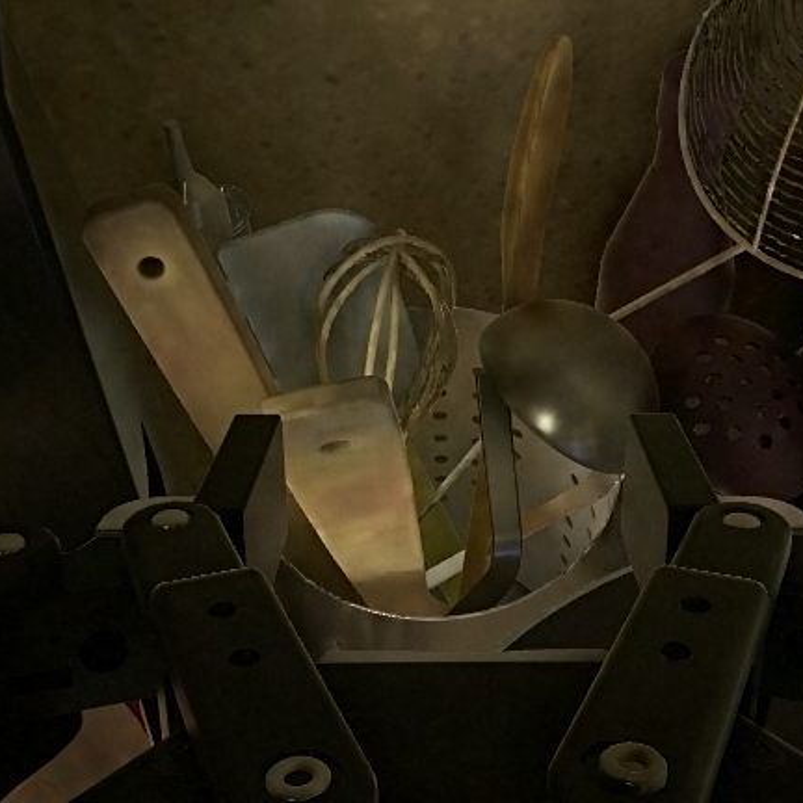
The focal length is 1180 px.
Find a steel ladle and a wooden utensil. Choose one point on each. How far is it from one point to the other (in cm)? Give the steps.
Steel ladle: pixel (564, 374), depth: about 31.2 cm
Wooden utensil: pixel (220, 367), depth: about 31.8 cm
Gap across the image: about 9.2 cm
Depth gap = 31.8 - 31.2 = 0.6 cm
Total distance = sqrt(gap across the image^2 + depth gap^2) = sqrt(9.2^2 + 0.6^2) = 9.2 cm
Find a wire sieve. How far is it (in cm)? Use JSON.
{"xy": [651, 296], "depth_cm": 36.3}
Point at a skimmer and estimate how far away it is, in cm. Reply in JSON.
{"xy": [783, 473], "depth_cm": 34.4}
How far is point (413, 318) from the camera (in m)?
0.404
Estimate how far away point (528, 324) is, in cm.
32.2
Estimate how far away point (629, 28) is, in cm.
40.9
